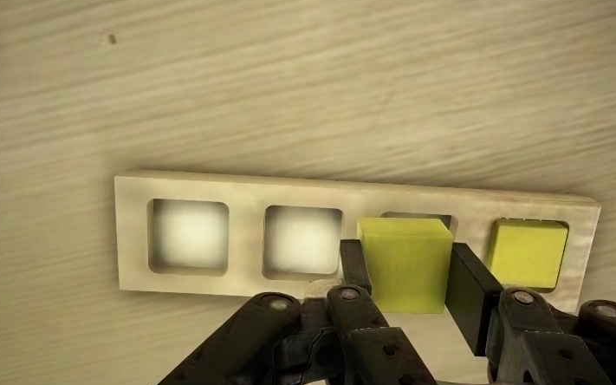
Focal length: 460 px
**Question:** Point (467, 290) and point (80, 315): which of them is farther from the lens?
**Answer:** Point (80, 315)

**Question:** Judge whether point (243, 35) lies more than 91 mm away from the camera. Answer yes or no.
**Answer:** Yes

**Question:** Point (24, 139) or point (388, 241): which one is nearer the camera?
**Answer:** Point (388, 241)

**Question:** For this image, determine the depth of point (357, 179). (Unit: mm)
**Answer:** About 213 mm

